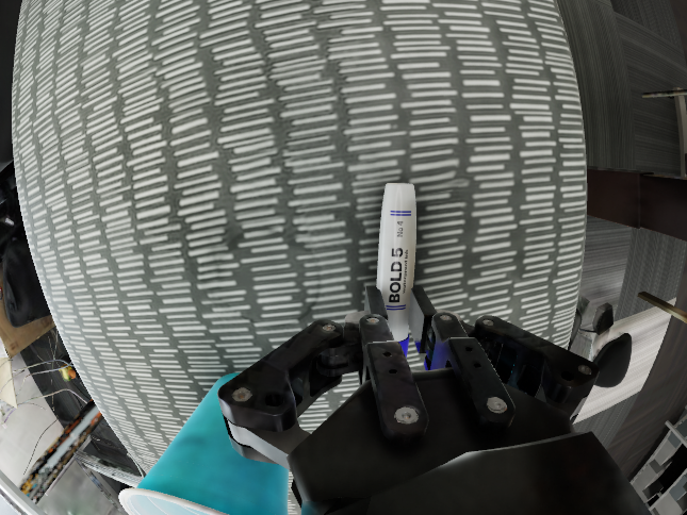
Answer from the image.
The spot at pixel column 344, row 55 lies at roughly 138 millimetres from the camera.
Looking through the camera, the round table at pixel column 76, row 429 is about 427 millimetres away.
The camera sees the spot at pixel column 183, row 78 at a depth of 140 millimetres.
